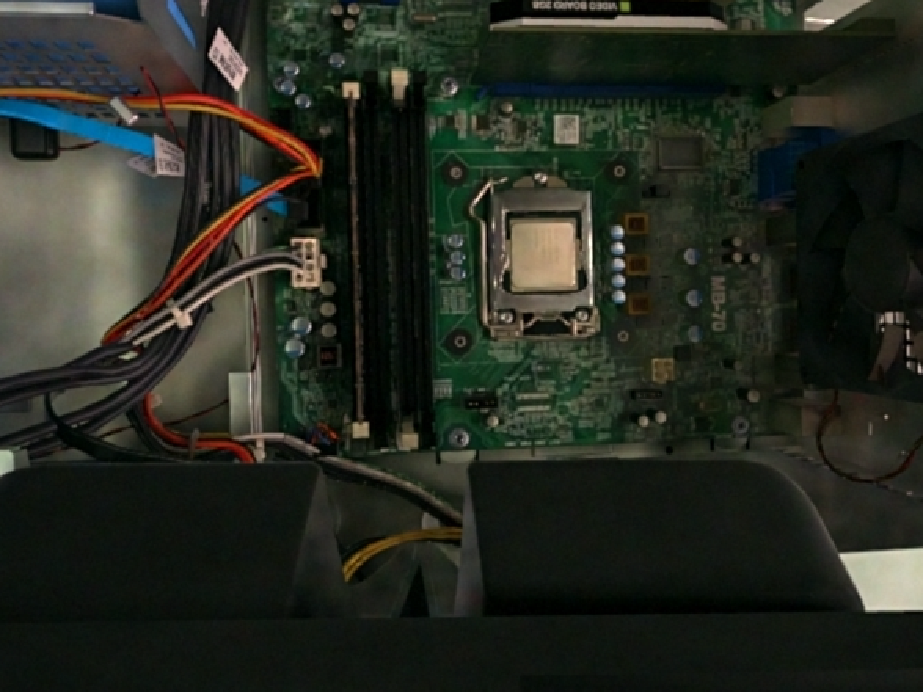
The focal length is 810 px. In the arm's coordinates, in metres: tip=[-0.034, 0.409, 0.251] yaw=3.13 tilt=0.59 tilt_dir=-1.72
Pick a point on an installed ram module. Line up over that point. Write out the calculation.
Installed ram module: pixel (358, 353)
Where the gripper would land: (386, 421)
Gap right in the image ≈ -0.011 m
Gap up in the image ≈ 0.030 m
Image right, in the arm's axes = (cos(yaw), sin(yaw)) = (cos(3.13), sin(3.13)) = (-1.000, 0.012)
Image up, in the arm's axes = (-sin(yaw), cos(yaw)) = (-0.012, -1.000)
Move = gap right × image right + gap up × image up = -0.011 × (-1.000, 0.012) + 0.030 × (-0.012, -1.000) = (0.011, -0.030) m
New position = tip + move = (-0.034, 0.409) + (0.011, -0.030) = (-0.023, 0.379) m
Length of the move = √(0.011² + (-0.030)²) = 0.032 m
Lined up before moving (within 0.02 m)? 0.032 ≥ 0.02, so no
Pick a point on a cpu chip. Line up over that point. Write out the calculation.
Cpu chip: pixel (543, 240)
Where the gripper would land: (386, 421)
Gap right in the image ≈ 0.070 m
Gap up in the image ≈ 0.078 m
Image right, in the arm's axes = (cos(yaw), sin(yaw)) = (cos(3.13), sin(3.13)) = (-1.000, 0.012)
Image up, in the arm's axes = (-sin(yaw), cos(yaw)) = (-0.012, -1.000)
Move = gap right × image right + gap up × image up = 0.070 × (-1.000, 0.012) + 0.078 × (-0.012, -1.000) = (-0.071, -0.077) m
New position = tip + move = (-0.034, 0.409) + (-0.071, -0.077) = (-0.105, 0.332) m
Length of the move = √((-0.071)² + (-0.077)²) = 0.105 m
Lined up before moving (within 0.02 m)? 0.105 ≥ 0.02, so no
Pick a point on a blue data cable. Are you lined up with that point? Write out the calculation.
Blue data cable: pixel (175, 163)
Where the gripper would land: (386, 421)
Gap right in the image ≈ -0.080 m
Gap up in the image ≈ 0.103 m
Image right, in the arm's axes = (cos(yaw), sin(yaw)) = (cos(3.13), sin(3.13)) = (-1.000, 0.012)
Image up, in the arm's axes = (-sin(yaw), cos(yaw)) = (-0.012, -1.000)
Move = gap right × image right + gap up × image up = -0.080 × (-1.000, 0.012) + 0.103 × (-0.012, -1.000) = (0.079, -0.104) m
New position = tip + move = (-0.034, 0.409) + (0.079, -0.104) = (0.045, 0.305) m
Length of the move = √(0.079² + (-0.104)²) = 0.131 m
Lined up (within 0.02 m)? 0.131 ≥ 0.02, so no
